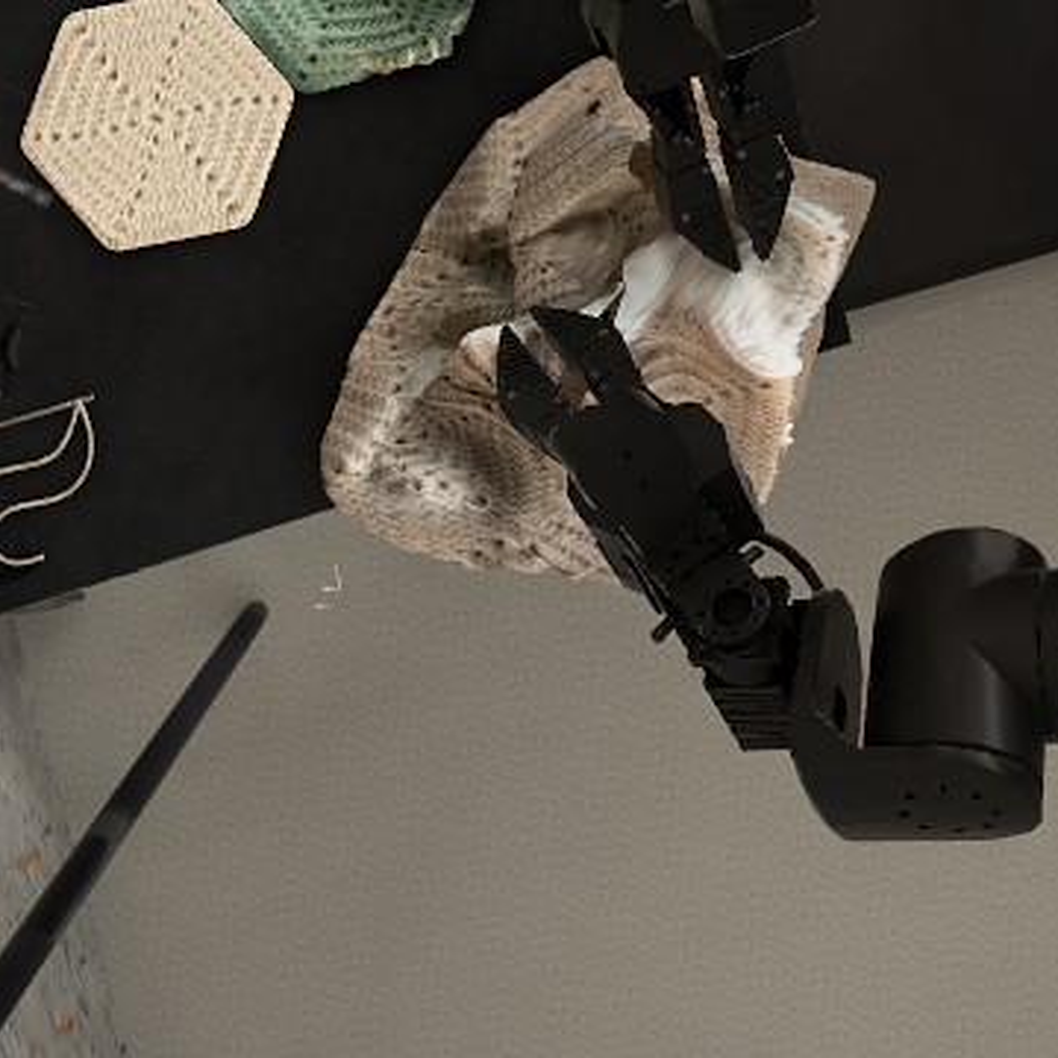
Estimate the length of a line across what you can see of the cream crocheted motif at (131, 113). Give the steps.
True span ≈ 15.0 cm
Edges: (41, 82), (269, 162)
Span in the image = √((269 − 41)² + (162 − 82)²) = 242 px
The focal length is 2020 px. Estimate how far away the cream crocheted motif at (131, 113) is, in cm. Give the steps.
Distance = focal length × true span / span in the image = 2020 × 15.0 / 242 = 125.2 cm
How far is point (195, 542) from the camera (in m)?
1.25
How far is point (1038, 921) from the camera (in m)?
1.98
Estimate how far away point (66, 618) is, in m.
1.99
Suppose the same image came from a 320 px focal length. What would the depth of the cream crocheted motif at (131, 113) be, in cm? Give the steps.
Distance = focal length × true span / span in the image = 320 × 15.0 / 242 = 19.8 cm
